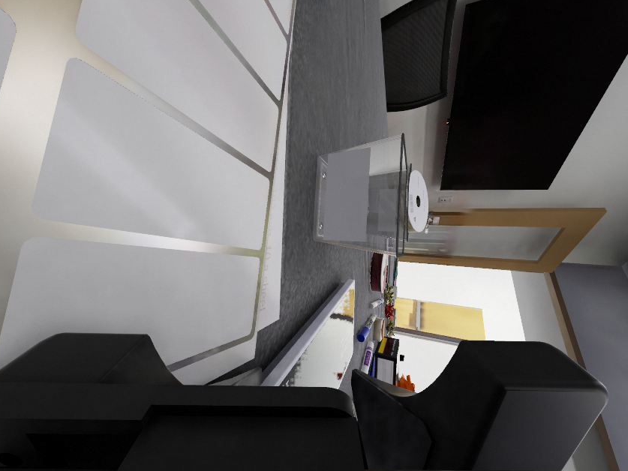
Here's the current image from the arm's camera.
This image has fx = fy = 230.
> distance the clear box at x=361, y=190 and the surface at x=117, y=345
I get 18.0 centimeters.
> distance the surface at x=172, y=10 and the surface at x=284, y=73
I get 8.5 centimeters.
> distance the surface at x=449, y=19 and the surface at x=101, y=154
I get 142.3 centimeters.
> distance the surface at x=125, y=233 and the surface at x=369, y=20
I get 52.8 centimeters.
> How far is the clear box at x=361, y=190 from where the picture was taken?
The clear box at x=361, y=190 sits about 19.6 centimeters away.
> What's farther from the viewpoint: the surface at x=284, y=73 or the surface at x=101, y=154?
The surface at x=284, y=73, by depth.
> Depth estimate for the surface at x=449, y=19, please.
That's 98.3 centimeters.
> Could you check if the surface at x=172, y=10 is closer to the camera than 4 centimeters? (yes/no)
no
